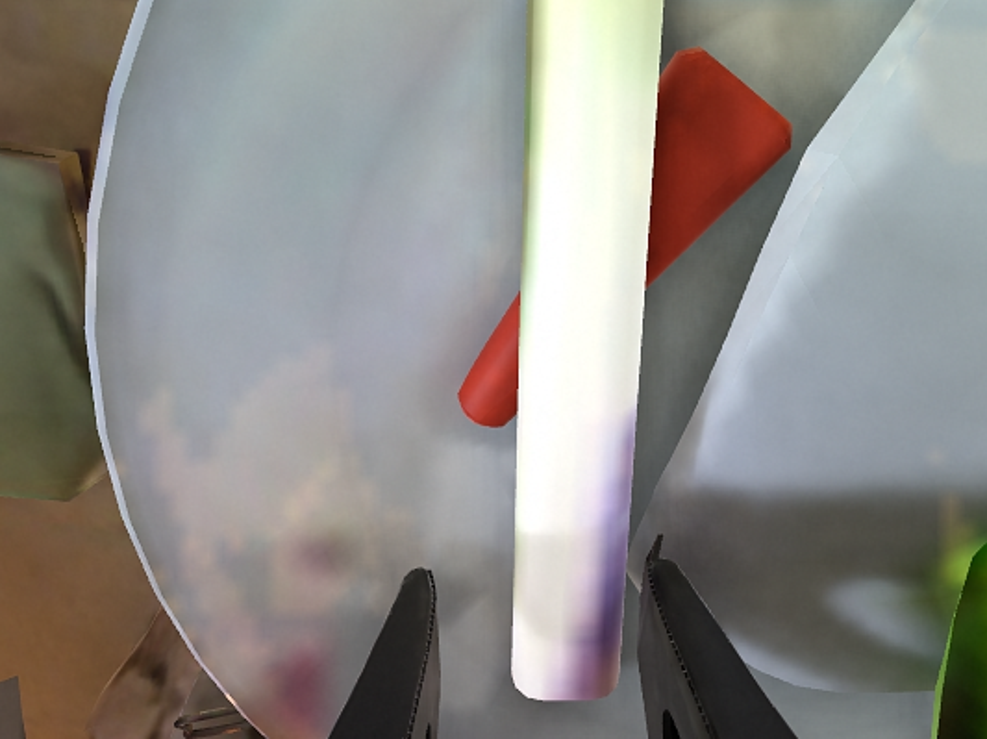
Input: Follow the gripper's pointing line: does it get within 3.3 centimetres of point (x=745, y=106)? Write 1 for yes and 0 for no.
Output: 0
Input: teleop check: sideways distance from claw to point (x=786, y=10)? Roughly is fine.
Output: right: 3 centimetres
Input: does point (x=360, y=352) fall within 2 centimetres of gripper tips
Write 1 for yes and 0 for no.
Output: 0
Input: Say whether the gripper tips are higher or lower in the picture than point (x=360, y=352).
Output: lower
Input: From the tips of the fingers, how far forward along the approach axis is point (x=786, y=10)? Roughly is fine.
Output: 3 centimetres
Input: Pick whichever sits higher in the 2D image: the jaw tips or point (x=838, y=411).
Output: point (x=838, y=411)
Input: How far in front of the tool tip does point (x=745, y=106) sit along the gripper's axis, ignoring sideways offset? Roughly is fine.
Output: 2 centimetres
